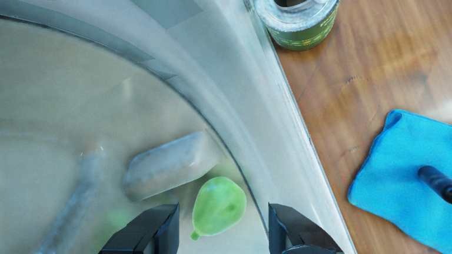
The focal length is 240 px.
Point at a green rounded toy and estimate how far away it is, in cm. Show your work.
Pixel: (230, 200)
Edge pixels: (216, 234), (222, 177)
Span in pixels = sqrt((222 - 216)**2 + (234 - 177)**2) = 57 px
Actual span ~ 3.7 cm
Depth = focal length * actual span / span in pixels = 240 * 3.7 / 57 = 15.6 cm
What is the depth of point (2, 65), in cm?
8.3
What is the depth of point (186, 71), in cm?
12.6
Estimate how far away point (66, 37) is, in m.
0.082
